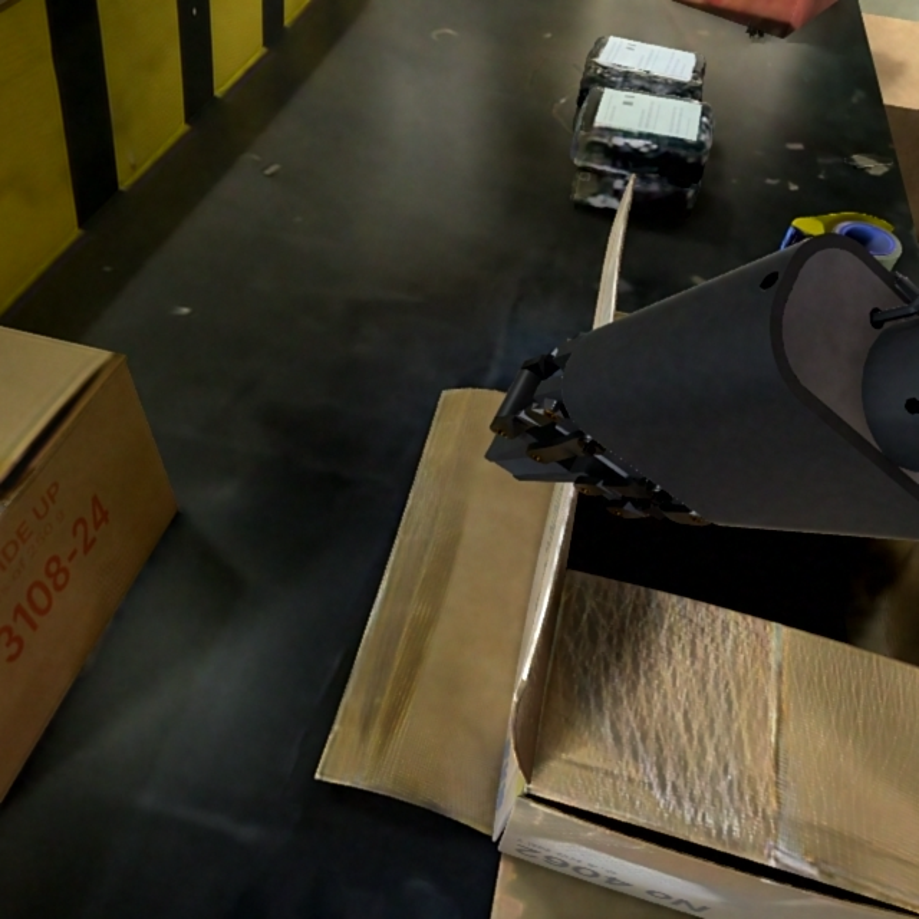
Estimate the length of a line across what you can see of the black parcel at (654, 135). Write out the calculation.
Real size ≈ 18.7 cm
Endpoints: (576, 123), (710, 145)
Size in pixels = √((710 − 576)² + (145 − 123)²) = 136 px
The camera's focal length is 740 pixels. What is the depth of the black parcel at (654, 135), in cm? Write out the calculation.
Distance = focal length × real size ÷ size in pixels = 740 × 18.7 ÷ 136 = 101.8 cm
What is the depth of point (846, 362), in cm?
17.2
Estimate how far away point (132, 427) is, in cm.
60.7
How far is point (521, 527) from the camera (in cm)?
71.0
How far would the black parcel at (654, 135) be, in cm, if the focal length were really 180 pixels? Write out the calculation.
Distance = focal length × real size ÷ size in pixels = 180 × 18.7 ÷ 136 = 24.8 cm
